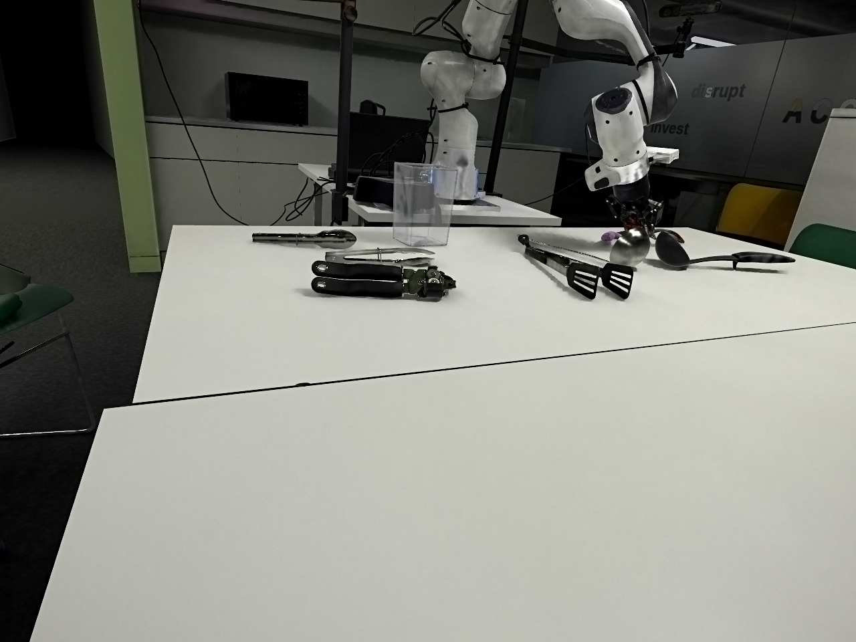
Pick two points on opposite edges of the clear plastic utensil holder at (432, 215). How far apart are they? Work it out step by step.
Real size ≈ 13.0 cm
Edge pixels: (393, 203), (452, 206)
Size in pixels = √((452 − 393)² + (206 − 203)²) = 59 px
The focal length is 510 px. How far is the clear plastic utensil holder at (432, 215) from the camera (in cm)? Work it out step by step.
Depth = focal length × real size ÷ size in pixels = 510 × 13.0 ÷ 59 = 112.4 cm
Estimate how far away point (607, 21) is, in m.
1.05
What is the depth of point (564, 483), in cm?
37.8
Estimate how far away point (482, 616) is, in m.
0.27
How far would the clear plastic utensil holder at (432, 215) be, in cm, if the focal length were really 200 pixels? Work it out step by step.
Depth = focal length × real size ÷ size in pixels = 200 × 13.0 ÷ 59 = 44.1 cm
